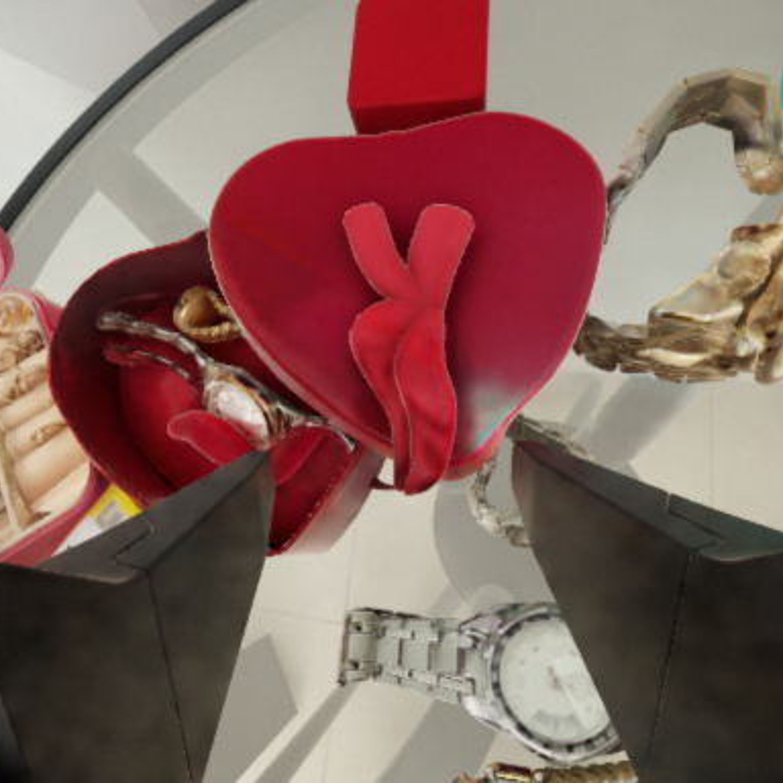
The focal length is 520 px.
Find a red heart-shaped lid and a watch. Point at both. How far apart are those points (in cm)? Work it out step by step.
Red heart-shaped lid: pixel (441, 308), depth ≈ 15.1 cm
Watch: pixel (221, 384), depth ≈ 19.0 cm
Difference across the image ≈ 7.7 cm
Depth difference = 19.0 − 15.1 = 3.9 cm
Distance = √(difference across the image² + depth difference²) = √(7.7² + 3.9²) = 8.6 cm
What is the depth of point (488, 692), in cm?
16.2
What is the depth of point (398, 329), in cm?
14.9
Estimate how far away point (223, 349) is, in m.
0.220
